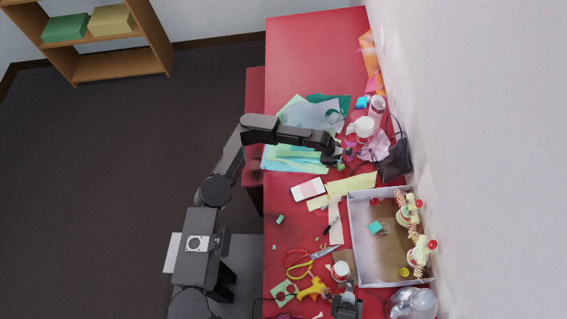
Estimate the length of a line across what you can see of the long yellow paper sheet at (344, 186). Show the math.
Real size ~ 21.1 cm
Endpoints: (327, 191), (375, 178)
Apparent size = sqrt((375 - 327)**2 + (191 - 178)**2) = 50 px
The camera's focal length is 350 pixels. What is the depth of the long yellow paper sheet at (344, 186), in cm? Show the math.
Distance from the camera = focal length * real size / apparent size = 350 * 21.1 / 50 = 147.7 cm
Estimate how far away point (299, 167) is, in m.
1.601
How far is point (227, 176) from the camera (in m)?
1.332
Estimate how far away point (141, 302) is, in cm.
213.0
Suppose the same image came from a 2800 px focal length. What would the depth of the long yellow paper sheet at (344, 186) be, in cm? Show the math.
Distance from the camera = focal length * real size / apparent size = 2800 * 21.1 / 50 = 1181.6 cm
